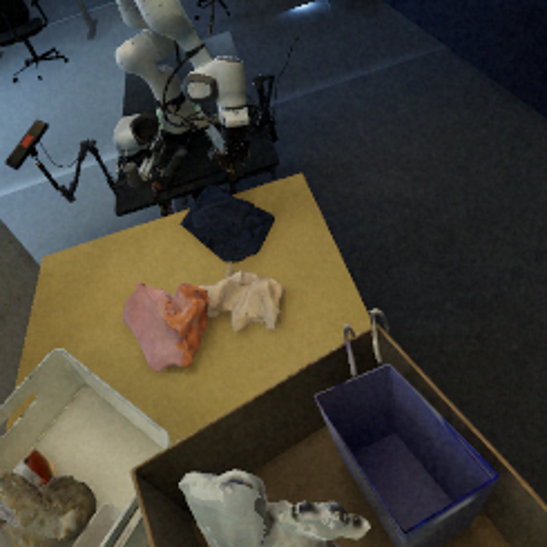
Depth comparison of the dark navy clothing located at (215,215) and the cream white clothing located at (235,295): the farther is the dark navy clothing.
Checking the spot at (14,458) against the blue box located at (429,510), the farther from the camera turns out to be the spot at (14,458).
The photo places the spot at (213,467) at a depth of 36.0 inches.
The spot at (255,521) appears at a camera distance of 23.5 inches.
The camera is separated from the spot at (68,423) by 45.3 inches.
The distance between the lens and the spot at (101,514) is 37.2 inches.
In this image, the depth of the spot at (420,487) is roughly 37.4 inches.
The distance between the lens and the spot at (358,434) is 37.7 inches.
